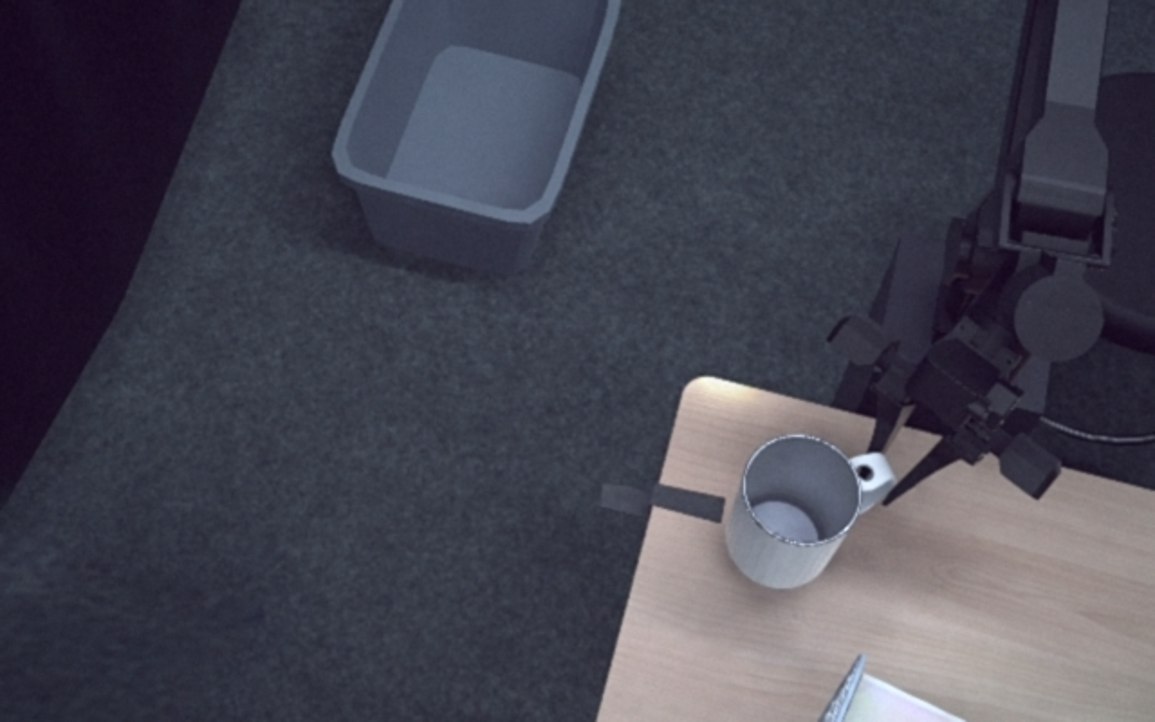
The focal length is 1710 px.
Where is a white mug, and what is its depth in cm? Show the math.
Location: (789, 481)
Edge pixels: (749, 458), (842, 539)
Size in the image = sqrt((842 - 749)^2 + (539 - 458)^2) = 123 px
True size: about 8.6 cm
Depth = focal length * true size / size in the image = 1710 * 8.6 / 123 = 119.6 cm
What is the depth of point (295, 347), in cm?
212.2
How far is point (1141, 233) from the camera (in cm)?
175.2
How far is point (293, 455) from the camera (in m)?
2.05
